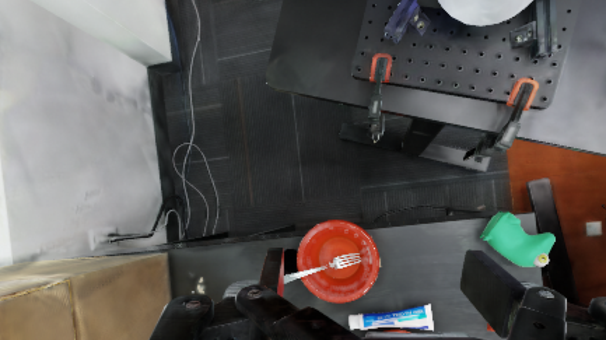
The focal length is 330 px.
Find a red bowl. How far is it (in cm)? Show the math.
Position in the image: (357, 277)
Opposite edges: (337, 219), (337, 303)
Size in pixels = 303 - 219 = 84 px
Actual size: about 17.7 cm
Depth = focal length * actual size / size in pixels = 330 * 17.7 / 84 = 69.5 cm
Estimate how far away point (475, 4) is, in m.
0.433
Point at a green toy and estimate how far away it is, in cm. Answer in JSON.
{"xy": [512, 238], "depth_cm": 63.3}
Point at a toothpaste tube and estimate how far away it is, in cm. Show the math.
Position in the image: (426, 316)
Opposite edges: (359, 326), (432, 316)
Size in pixels = sqrt((432 - 359)^2 + (326 - 316)^2) = 74 px
Actual size: about 15.3 cm
Depth = focal length * actual size / size in pixels = 330 * 15.3 / 74 = 68.2 cm
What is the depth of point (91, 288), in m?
0.599
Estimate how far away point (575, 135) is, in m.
0.493
